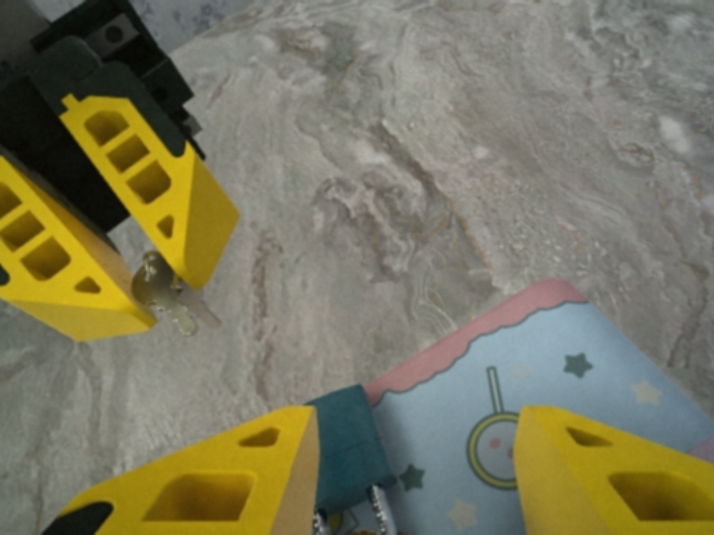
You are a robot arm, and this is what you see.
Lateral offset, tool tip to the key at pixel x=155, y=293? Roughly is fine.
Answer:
left 0.07m
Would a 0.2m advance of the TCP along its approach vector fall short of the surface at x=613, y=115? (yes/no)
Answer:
yes
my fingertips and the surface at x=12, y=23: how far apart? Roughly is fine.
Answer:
about 0.18m
